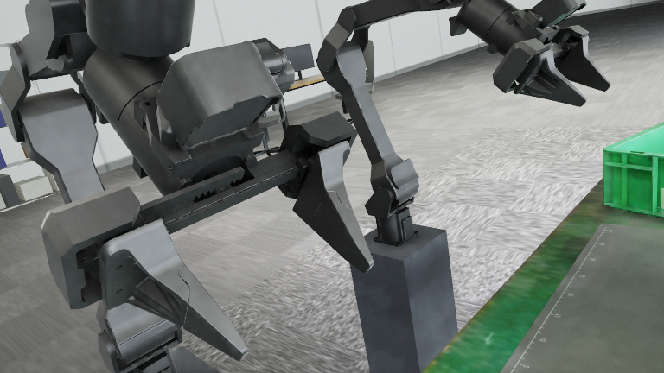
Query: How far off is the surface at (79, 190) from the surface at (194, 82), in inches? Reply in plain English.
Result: About 15.1 inches, straight-line.
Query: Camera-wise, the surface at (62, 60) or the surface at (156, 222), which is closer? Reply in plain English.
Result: The surface at (156, 222).
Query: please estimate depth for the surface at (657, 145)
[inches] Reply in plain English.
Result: Somewhere near 36.0 inches.
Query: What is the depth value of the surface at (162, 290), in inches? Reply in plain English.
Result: 9.3 inches.
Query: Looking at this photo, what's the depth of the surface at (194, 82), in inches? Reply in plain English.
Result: About 8.4 inches.
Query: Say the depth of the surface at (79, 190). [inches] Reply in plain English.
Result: The surface at (79, 190) sits about 20.6 inches away.
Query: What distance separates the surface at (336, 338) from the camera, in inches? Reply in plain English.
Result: Around 77.6 inches.
